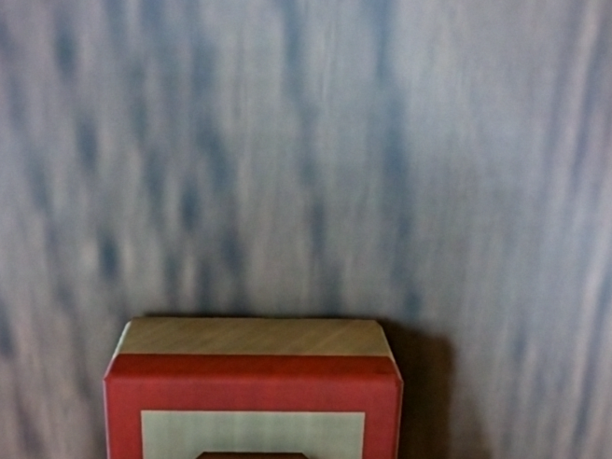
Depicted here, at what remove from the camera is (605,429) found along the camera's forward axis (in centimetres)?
9.8

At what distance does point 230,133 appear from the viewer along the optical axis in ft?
0.27

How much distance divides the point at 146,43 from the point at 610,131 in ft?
0.18

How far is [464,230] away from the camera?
8.8 cm

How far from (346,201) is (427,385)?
0.03 metres

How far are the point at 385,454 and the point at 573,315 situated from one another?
0.03 m

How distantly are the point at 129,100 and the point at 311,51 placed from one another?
0.02m

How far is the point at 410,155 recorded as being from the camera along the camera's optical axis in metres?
0.09

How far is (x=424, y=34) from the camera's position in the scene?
8.1 cm

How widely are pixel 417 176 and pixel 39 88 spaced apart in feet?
0.15

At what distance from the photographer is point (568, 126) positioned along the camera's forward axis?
8.5cm

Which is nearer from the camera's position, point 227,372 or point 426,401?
point 227,372

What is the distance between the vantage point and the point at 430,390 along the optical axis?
0.09 metres

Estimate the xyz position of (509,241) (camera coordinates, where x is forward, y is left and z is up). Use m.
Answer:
(0.089, -0.025, -0.001)

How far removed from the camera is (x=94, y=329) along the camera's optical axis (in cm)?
8.9

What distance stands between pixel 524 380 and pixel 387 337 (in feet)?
0.06

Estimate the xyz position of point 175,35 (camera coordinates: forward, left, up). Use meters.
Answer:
(0.079, 0.014, 0.021)

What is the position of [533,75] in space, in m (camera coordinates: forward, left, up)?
(0.083, -0.026, 0.017)

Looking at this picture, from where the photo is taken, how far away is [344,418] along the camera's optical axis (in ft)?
0.25
